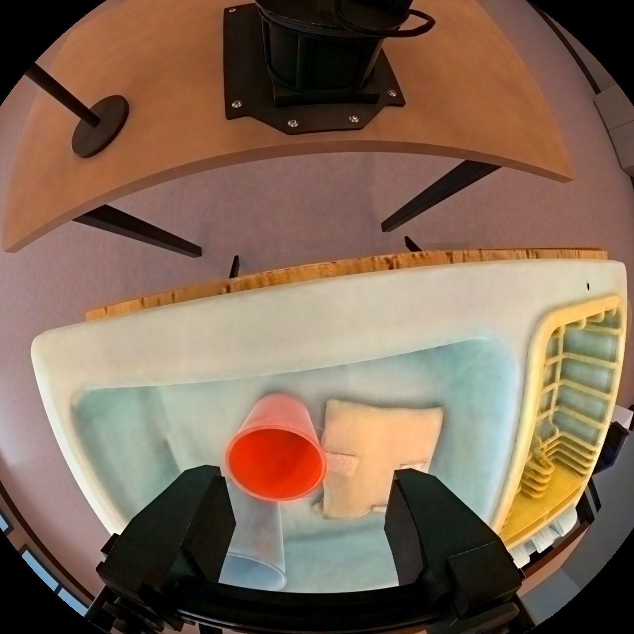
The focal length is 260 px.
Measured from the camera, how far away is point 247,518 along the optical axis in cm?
10.4

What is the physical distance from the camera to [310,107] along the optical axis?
167 millimetres

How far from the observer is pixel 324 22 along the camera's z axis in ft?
0.248

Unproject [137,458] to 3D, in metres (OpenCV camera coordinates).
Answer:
(-0.107, 0.085, 0.115)

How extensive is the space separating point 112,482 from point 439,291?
178 mm

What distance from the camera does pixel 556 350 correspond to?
153mm

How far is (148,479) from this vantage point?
4.59 inches

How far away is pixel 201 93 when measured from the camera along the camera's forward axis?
160 mm

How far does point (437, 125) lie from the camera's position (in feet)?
0.589

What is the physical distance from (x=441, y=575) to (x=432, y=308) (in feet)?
0.257

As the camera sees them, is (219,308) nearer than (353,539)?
Yes

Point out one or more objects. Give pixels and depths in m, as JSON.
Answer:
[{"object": "yellow dish rack", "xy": [523, 516], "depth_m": 0.110}, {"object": "red cup", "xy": [284, 450], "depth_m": 0.134}]

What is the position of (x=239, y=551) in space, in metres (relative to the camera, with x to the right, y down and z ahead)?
(-0.035, 0.104, 0.080)

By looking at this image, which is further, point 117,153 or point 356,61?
point 117,153

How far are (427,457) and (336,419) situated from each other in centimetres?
6.8

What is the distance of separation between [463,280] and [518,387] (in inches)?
2.35

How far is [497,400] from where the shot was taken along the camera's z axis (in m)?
0.102

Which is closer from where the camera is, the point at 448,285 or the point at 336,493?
the point at 448,285
